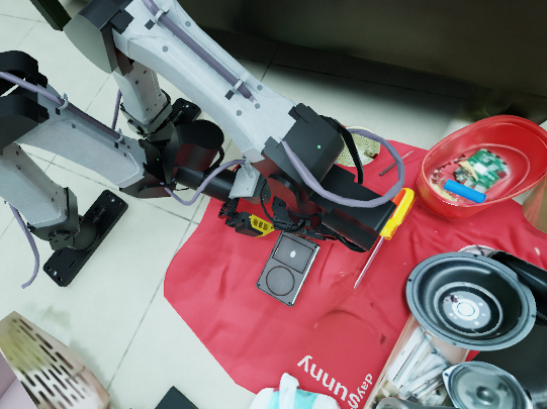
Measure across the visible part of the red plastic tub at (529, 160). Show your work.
True size ≈ 12.3 cm
Edge pixels: (466, 126), (499, 202)
Size in the image = √((499 − 466)² + (202 − 126)²) = 83 px
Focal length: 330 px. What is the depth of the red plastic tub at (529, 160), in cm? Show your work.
Depth = focal length × true size / size in the image = 330 × 12.3 / 83 = 48.9 cm
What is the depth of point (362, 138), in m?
0.621
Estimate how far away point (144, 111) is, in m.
0.540
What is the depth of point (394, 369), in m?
0.458
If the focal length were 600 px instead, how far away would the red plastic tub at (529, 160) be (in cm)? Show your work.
Depth = focal length × true size / size in the image = 600 × 12.3 / 83 = 88.9 cm
